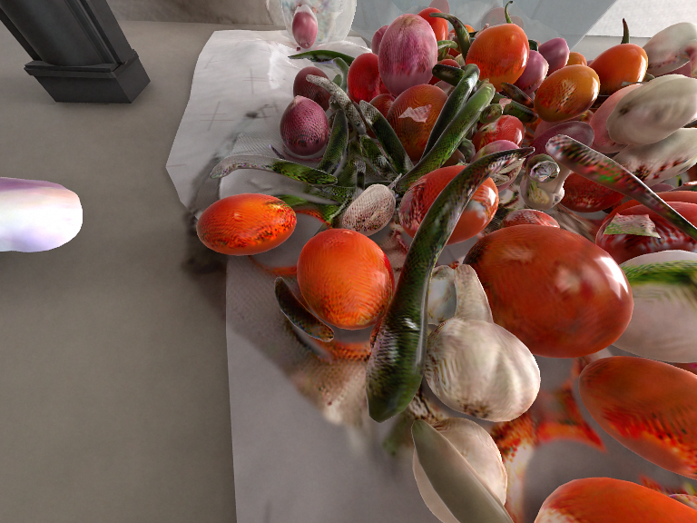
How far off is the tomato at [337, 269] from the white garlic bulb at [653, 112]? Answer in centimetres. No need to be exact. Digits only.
21
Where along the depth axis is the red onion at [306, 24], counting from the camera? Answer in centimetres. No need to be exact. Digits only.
34
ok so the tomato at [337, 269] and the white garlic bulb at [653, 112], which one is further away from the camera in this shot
white garlic bulb
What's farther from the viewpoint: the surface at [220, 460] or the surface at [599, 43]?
surface at [599, 43]
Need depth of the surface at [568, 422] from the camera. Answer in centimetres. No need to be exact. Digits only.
9
